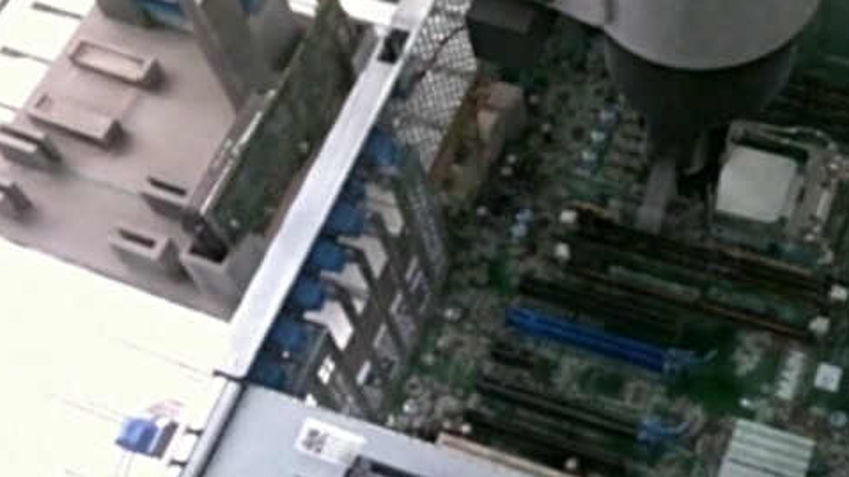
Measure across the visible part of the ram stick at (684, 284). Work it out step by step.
True size: about 13.2 cm
Edge pixels: (567, 251), (815, 322)
Apparent size = sqrt((815 - 567)^2 + (322 - 251)^2) = 258 px
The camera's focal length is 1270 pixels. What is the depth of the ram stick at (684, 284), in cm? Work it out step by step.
Depth = focal length * true size / apparent size = 1270 * 13.2 / 258 = 65.0 cm
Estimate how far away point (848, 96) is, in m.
0.71
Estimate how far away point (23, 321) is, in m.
0.74
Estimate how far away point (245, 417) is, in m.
0.51
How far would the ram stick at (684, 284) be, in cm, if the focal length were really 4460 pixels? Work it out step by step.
Depth = focal length * true size / apparent size = 4460 * 13.2 / 258 = 228.2 cm
